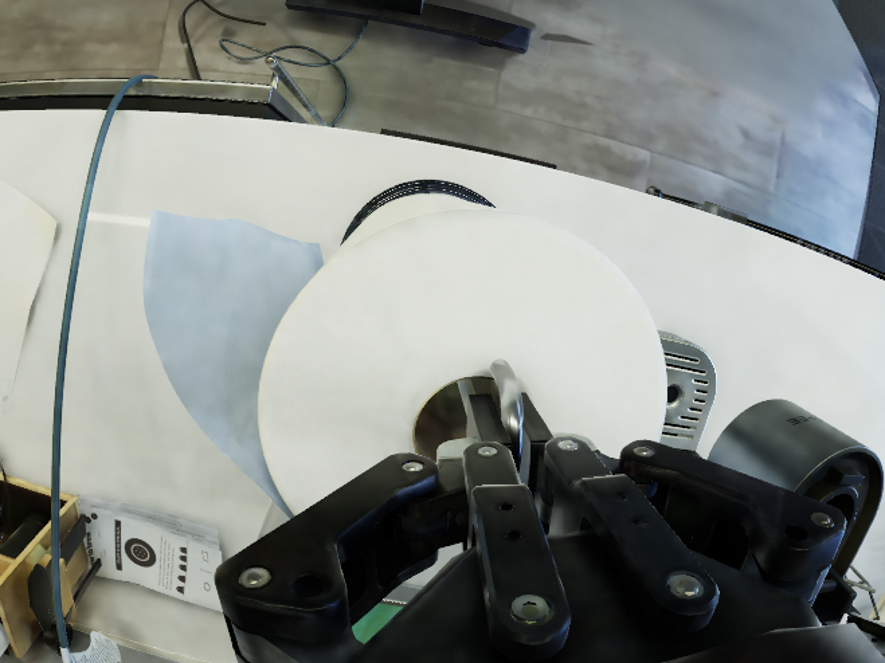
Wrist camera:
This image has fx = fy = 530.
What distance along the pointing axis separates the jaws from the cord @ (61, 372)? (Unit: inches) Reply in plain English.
The forward offset of the cord @ (61, 372) from the gripper's fingertips along the gripper's axis is 9.4 in.
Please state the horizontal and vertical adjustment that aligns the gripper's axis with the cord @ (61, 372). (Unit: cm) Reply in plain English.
In gripper coordinates, pointing the fingers straight at the cord @ (61, 372) calls for a shift of 34.0 cm to the left and 7.1 cm down.
